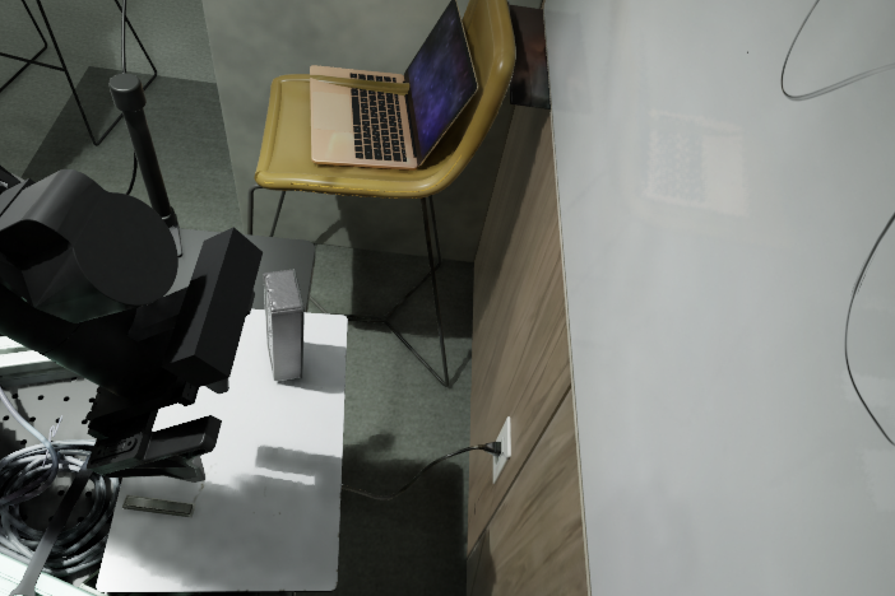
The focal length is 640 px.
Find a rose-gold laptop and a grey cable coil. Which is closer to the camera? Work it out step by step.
Rose-gold laptop: pixel (400, 124), depth ≈ 133.7 cm
Grey cable coil: pixel (3, 531), depth ≈ 58.2 cm
Comparison: 58.2 < 133.7
Answer: grey cable coil
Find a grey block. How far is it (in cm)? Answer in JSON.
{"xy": [292, 321], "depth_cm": 59.2}
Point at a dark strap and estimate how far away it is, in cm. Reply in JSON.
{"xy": [72, 497], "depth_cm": 59.1}
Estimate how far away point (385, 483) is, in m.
1.667
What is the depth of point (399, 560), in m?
1.562
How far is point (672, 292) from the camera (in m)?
0.580
